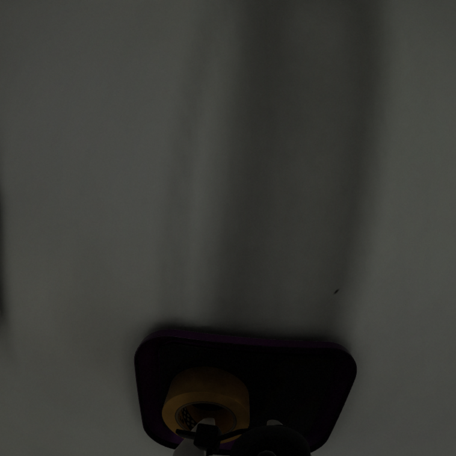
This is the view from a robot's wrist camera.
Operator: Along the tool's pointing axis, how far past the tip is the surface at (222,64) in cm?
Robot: About 2.6 cm
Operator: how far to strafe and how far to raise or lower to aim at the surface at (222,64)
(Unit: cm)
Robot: Left by 0.5 cm; up by 15.1 cm
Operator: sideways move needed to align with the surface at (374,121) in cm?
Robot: Right by 6.0 cm
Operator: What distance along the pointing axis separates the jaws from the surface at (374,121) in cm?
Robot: About 2.5 cm
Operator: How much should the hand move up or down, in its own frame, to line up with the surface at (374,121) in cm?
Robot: Up by 13.0 cm
